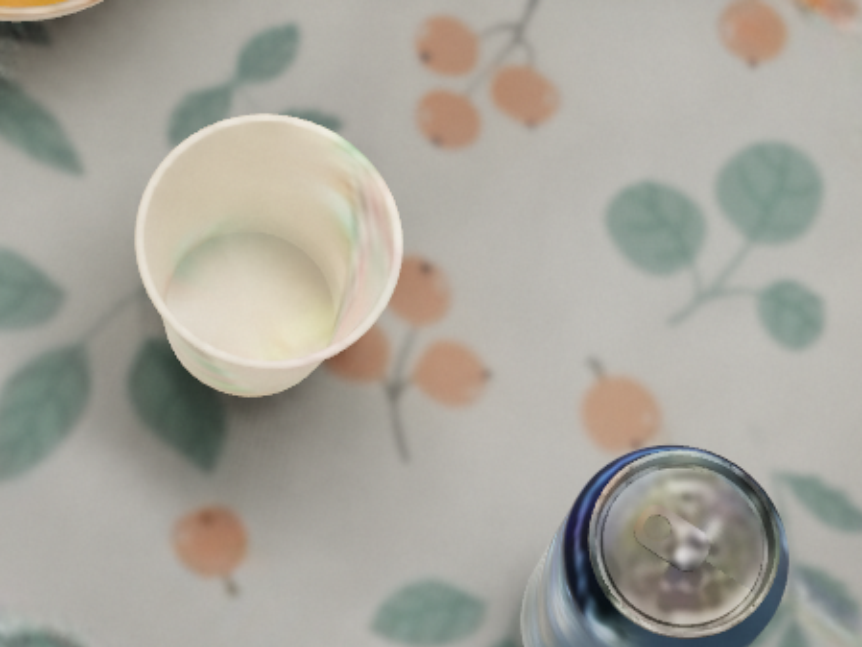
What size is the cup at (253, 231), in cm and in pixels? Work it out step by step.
True size: about 7.8 cm
Endpoints: (186, 138), (340, 351)
Size in pixels = sqrt((340 - 186)^2 + (351 - 138)^2) = 263 px
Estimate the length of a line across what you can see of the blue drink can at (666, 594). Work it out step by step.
True size: about 6.4 cm
Endpoints: (557, 529), (748, 644)
Size in pixels = sqrt((748 - 557)^2 + (644 - 529)^2) = 223 px
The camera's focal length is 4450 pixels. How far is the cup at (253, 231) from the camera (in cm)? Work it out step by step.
Distance from the camera = focal length * true size / size in pixels = 4450 * 7.8 / 263 = 132.0 cm
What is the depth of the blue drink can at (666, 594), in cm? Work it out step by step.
Distance from the camera = focal length * true size / size in pixels = 4450 * 6.4 / 223 = 127.7 cm
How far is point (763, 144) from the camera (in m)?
1.419
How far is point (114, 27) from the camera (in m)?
1.391
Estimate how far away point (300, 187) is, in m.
1.344
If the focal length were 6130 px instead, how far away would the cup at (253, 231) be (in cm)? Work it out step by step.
Distance from the camera = focal length * true size / size in pixels = 6130 * 7.8 / 263 = 181.8 cm
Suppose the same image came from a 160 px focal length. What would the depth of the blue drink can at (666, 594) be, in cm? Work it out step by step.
Distance from the camera = focal length * true size / size in pixels = 160 * 6.4 / 223 = 4.6 cm
